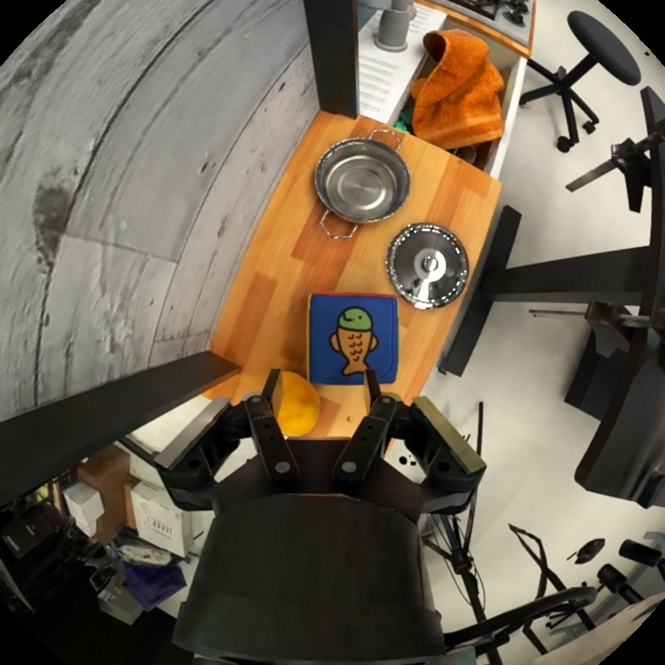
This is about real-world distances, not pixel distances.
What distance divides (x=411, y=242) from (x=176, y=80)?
10.58 inches

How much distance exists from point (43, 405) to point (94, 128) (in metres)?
0.143

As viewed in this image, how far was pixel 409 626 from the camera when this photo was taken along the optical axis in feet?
0.125

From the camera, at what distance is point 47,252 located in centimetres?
8.2

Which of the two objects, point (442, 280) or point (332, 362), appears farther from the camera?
point (442, 280)

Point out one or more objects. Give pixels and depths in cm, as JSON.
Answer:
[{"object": "purple bag", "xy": [153, 590], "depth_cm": 85.7}, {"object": "colourful cube toy", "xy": [349, 319], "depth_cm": 23.0}, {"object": "orange towel", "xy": [467, 103], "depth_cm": 28.0}, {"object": "small pan", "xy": [355, 176], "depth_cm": 29.7}, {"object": "silver lid", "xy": [414, 261], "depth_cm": 30.3}, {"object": "tripod stand", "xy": [454, 539], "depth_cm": 59.2}]

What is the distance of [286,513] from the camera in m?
0.063

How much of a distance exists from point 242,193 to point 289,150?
3.81 inches

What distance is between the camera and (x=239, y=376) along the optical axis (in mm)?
327

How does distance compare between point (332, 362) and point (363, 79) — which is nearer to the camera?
point (332, 362)

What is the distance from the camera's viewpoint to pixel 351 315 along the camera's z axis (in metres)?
0.230

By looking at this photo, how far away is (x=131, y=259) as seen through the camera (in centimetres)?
14.5

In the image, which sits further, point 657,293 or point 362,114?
point 362,114

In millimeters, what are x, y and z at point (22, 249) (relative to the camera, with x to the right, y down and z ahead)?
(-127, -34, 68)

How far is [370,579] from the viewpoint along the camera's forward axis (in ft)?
0.158

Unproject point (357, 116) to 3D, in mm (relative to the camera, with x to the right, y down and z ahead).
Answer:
(30, -260, 286)

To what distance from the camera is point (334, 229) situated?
0.307 meters

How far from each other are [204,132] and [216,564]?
219 mm
